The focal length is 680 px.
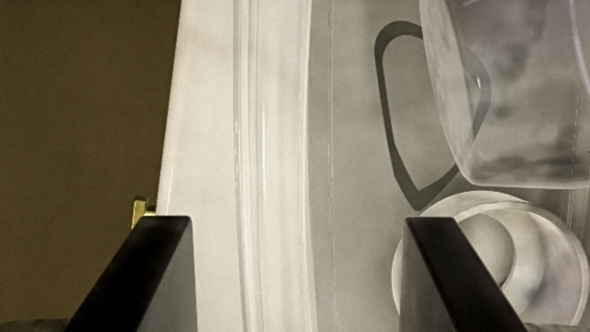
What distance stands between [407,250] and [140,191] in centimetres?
59.9

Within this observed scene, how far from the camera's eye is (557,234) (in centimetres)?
16.4

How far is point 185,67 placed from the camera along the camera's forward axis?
0.162 m

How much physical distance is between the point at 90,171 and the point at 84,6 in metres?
0.154

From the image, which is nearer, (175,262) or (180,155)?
(175,262)

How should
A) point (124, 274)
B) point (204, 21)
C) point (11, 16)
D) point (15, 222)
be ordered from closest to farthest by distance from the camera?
point (124, 274) → point (204, 21) → point (11, 16) → point (15, 222)

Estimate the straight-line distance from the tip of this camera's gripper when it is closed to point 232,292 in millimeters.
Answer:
82

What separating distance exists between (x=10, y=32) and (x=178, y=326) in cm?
60.0

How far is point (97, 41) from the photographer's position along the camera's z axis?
62.8cm

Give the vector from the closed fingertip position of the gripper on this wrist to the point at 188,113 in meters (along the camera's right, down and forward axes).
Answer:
(-0.025, -0.028, 0.065)

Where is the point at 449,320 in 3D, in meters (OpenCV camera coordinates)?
(0.015, 0.015, 0.068)

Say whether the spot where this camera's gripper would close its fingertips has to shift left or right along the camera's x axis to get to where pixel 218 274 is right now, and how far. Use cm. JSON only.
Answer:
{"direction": "left", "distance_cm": 2.0}

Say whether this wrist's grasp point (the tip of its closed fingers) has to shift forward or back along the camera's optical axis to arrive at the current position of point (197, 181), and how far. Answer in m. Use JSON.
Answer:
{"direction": "forward", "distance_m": 0.069}

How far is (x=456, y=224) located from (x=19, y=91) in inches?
24.03

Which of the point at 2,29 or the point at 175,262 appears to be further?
the point at 2,29

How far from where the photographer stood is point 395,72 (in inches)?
6.64

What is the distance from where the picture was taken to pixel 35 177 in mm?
652

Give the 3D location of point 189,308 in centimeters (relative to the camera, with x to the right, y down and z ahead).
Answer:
(-1.5, 2.0, 9.4)

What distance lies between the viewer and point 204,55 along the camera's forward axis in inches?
6.36

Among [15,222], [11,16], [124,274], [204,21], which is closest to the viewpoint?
[124,274]

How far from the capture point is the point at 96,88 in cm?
63.8

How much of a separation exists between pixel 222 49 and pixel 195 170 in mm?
30

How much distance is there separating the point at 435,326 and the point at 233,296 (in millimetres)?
110

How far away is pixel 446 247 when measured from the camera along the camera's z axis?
3.28 inches

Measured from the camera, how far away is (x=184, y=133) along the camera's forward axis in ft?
0.543

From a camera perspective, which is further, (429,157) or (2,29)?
(2,29)

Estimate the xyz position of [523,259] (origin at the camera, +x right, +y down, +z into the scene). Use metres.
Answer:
(0.060, 0.025, 0.179)
